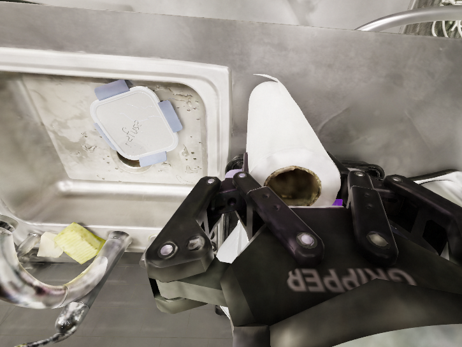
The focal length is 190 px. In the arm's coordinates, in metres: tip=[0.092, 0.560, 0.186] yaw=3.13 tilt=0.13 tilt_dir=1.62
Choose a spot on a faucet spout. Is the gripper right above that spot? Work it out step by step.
Faucet spout: at (32, 290)
Where the gripper would land: (264, 101)
Gap right in the picture ≈ -0.334 m
Gap up in the picture ≈ -0.211 m
Picture right, in the arm's axes = (cos(yaw), sin(yaw)) = (cos(3.13), sin(3.13)) = (-1.000, 0.012)
Picture up, in the arm's axes = (-sin(yaw), cos(yaw)) = (-0.012, -1.000)
Move = gap right · picture right + gap up · picture up = -0.334 · (-1.000, 0.012) + (-0.211) · (-0.012, -1.000) = (0.337, 0.207) m
New position = tip + move = (0.092, 0.560) + (0.337, 0.207) = (0.429, 0.767) m
Length of the move = √(0.337² + 0.207²) = 0.395 m
Lined up (within 0.02 m)? 0.395 ≥ 0.02, so no
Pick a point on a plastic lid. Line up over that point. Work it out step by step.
Plastic lid: at (144, 127)
Where the gripper would land: (264, 101)
Gap right in the picture ≈ -0.280 m
Gap up in the picture ≈ -0.093 m
Picture right, in the arm's axes = (cos(yaw), sin(yaw)) = (cos(3.13), sin(3.13)) = (-1.000, 0.012)
Picture up, in the arm's axes = (-sin(yaw), cos(yaw)) = (-0.012, -1.000)
Move = gap right · picture right + gap up · picture up = -0.280 · (-1.000, 0.012) + (-0.093) · (-0.012, -1.000) = (0.281, 0.090) m
New position = tip + move = (0.092, 0.560) + (0.281, 0.090) = (0.373, 0.650) m
Length of the move = √(0.281² + 0.090²) = 0.295 m
Lined up to begin with (within 0.02 m)? 0.295 ≥ 0.02, so no
